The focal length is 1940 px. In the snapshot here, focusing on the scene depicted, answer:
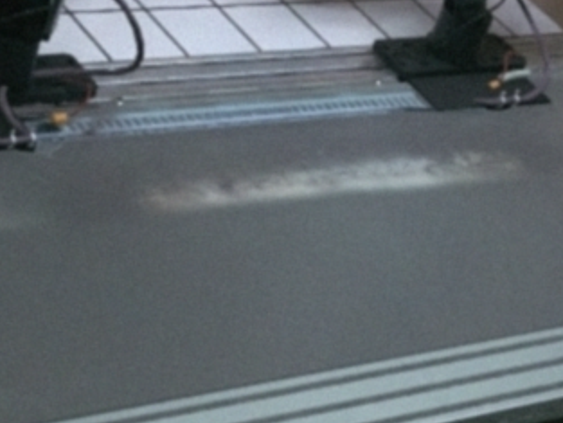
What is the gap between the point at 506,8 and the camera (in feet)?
8.272

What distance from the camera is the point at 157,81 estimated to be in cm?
210.5

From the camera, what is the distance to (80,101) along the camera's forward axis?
2.014 meters

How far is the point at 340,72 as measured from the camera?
2.234 metres

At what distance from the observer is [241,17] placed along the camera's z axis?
2279 millimetres
